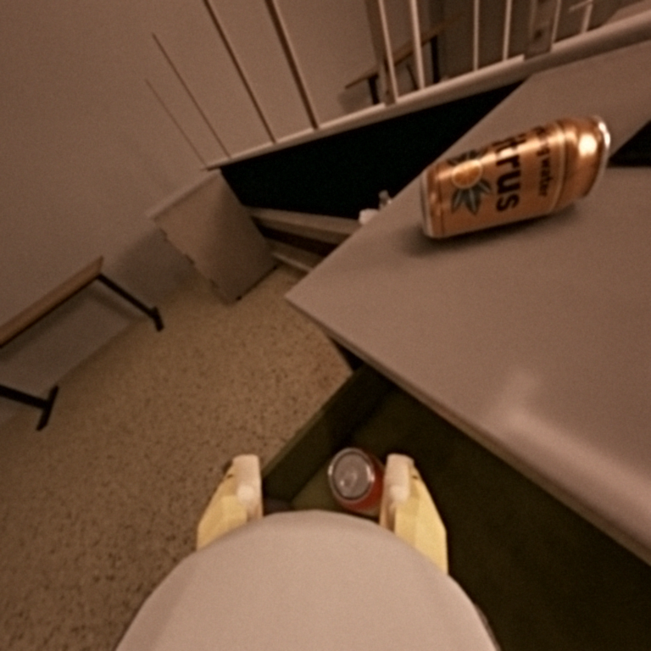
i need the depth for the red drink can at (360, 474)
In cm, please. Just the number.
27.9
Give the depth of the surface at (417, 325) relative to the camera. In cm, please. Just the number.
18.9
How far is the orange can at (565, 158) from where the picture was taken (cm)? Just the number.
16.4
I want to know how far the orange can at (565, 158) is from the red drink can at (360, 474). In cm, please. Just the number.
33.3
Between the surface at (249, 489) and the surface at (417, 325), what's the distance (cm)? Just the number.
15.3
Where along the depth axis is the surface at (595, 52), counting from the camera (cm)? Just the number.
37.7
